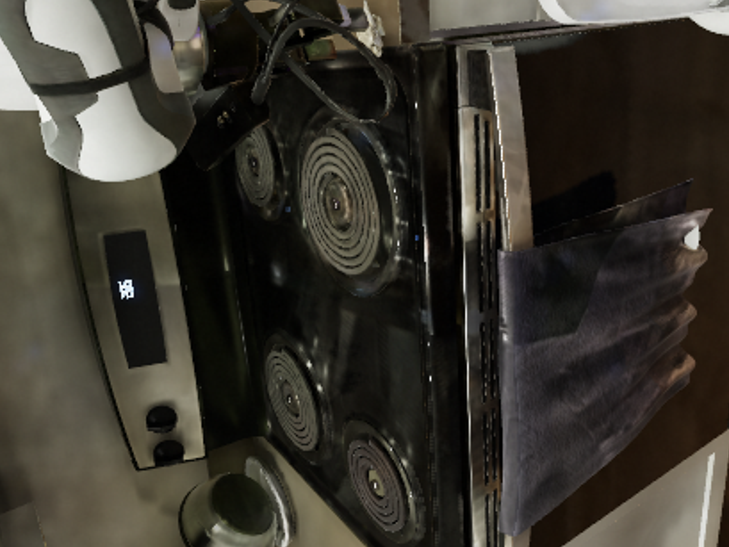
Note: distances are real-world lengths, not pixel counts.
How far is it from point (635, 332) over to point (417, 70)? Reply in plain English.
The 3D distance between point (635, 332) and point (417, 70) comes to 46.2 centimeters.
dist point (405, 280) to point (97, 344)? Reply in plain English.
Measured point to point, point (405, 280) and point (97, 344) are 64.6 centimeters apart.
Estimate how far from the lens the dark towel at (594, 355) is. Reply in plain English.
Judging by eye, the dark towel at (594, 355) is 80.3 centimeters from the camera.
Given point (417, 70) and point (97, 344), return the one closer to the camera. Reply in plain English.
The nearer to the camera, of point (417, 70) and point (97, 344), is point (417, 70).
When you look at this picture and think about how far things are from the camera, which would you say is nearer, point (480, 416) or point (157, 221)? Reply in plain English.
The nearer to the camera, of point (480, 416) and point (157, 221), is point (480, 416).
